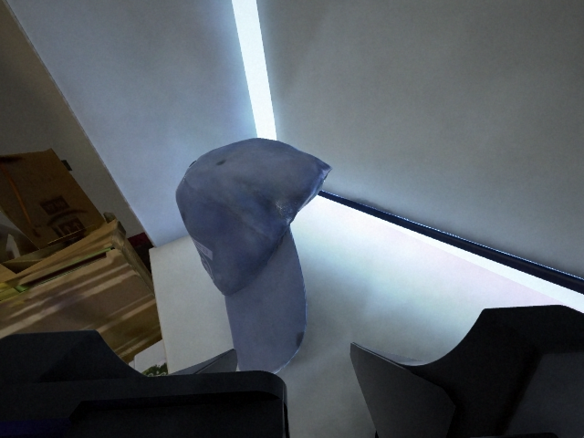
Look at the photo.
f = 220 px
Between the spot at pixel (272, 28) and the spot at pixel (294, 99), what's the distance? Give it in meters. Tell me briefly.
Answer:
Around 0.13 metres.
distance from camera to the spot at pixel (294, 99)? Give it in meters. Tell me briefly.
Answer:
The depth is 0.43 metres.
How much extra distance from the camera does the spot at pixel (272, 28) have compared with the spot at pixel (392, 411)? Give it in meters. Tell me briefly.
Answer:
The spot at pixel (272, 28) is 0.31 metres farther back.
What distance separates the spot at pixel (525, 271) from the camera? Give it in meters. Tell me briefly.
Answer:
It's about 0.25 metres away.
Quick one: depth of the spot at pixel (118, 228)? Give it in meters. Tell me briefly.
Answer:
0.69 metres or so.
